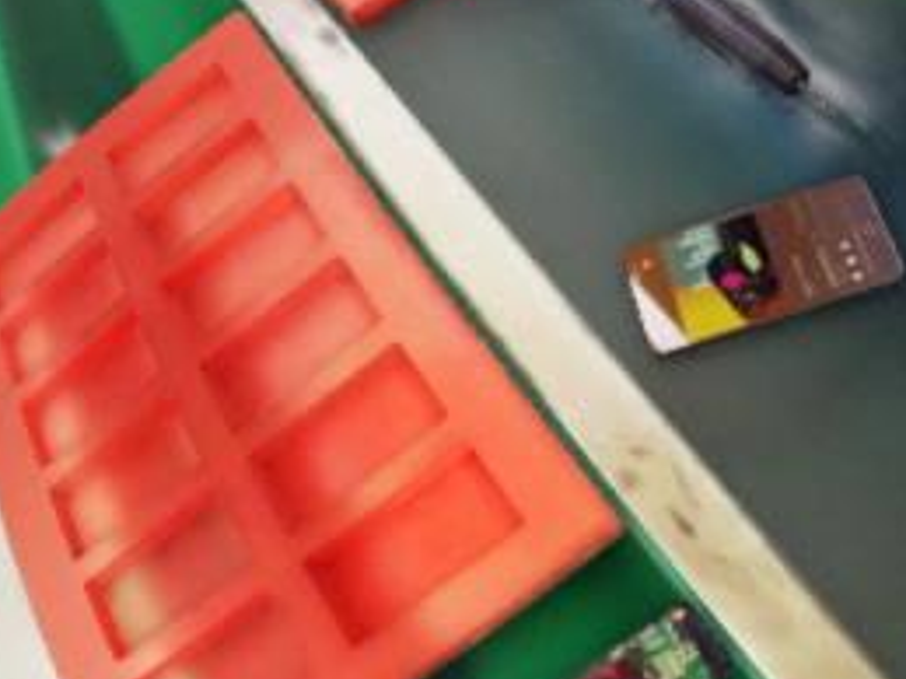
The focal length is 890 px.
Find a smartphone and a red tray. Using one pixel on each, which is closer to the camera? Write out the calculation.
Smartphone: at (802, 260), depth ≈ 52.6 cm
Red tray: at (169, 425), depth ≈ 60.2 cm
Compare the depths: 52.6 < 60.2
Answer: smartphone
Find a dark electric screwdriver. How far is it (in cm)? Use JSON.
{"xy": [774, 68], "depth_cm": 57.2}
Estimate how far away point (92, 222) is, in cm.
71.5
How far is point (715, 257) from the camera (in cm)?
54.2
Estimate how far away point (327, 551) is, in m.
0.522
